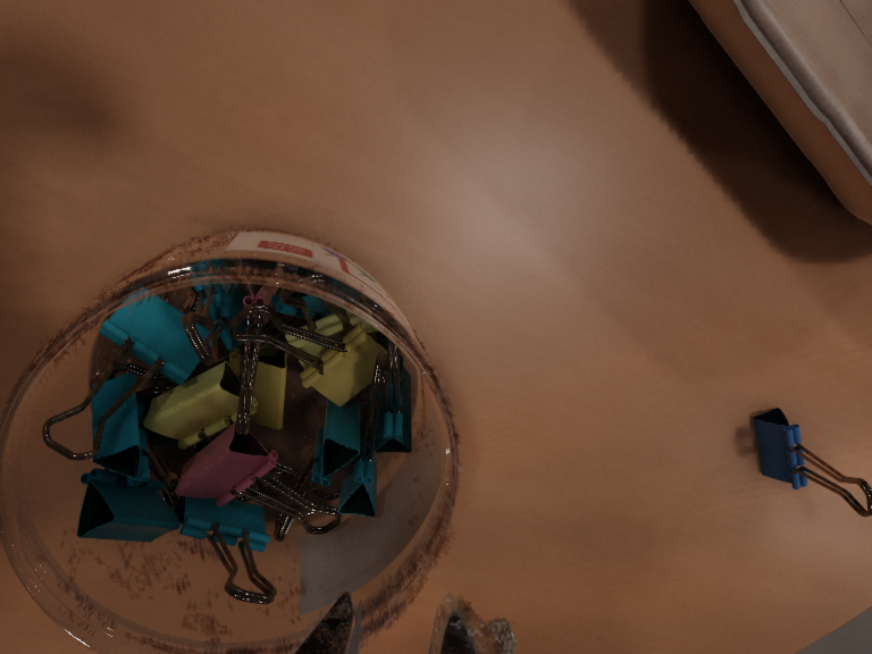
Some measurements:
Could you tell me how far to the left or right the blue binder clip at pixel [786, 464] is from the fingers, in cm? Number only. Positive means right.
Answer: +13.0
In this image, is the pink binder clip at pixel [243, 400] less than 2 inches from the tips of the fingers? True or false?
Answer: False.
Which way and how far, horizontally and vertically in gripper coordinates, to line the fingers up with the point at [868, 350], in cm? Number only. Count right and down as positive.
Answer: (+16.5, +1.4)
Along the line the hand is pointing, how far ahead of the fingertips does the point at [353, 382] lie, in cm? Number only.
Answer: 9.2
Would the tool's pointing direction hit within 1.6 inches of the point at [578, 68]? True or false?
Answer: False.
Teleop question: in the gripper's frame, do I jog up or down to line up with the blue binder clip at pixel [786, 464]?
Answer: down
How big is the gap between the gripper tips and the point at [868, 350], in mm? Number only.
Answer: 226
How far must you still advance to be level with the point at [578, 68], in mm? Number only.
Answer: 136
